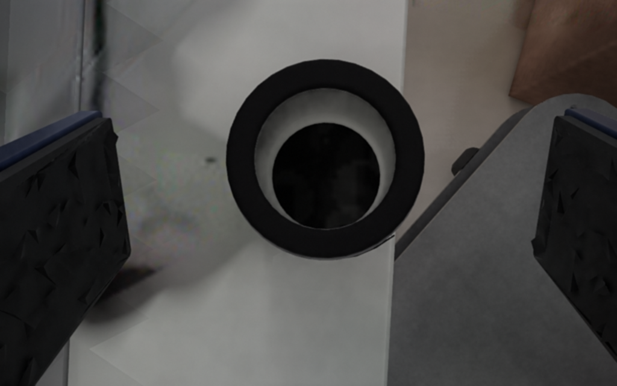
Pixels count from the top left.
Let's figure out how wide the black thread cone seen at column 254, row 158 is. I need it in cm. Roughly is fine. Around 3 cm.
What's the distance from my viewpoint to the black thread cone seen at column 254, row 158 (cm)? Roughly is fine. Around 7 cm.
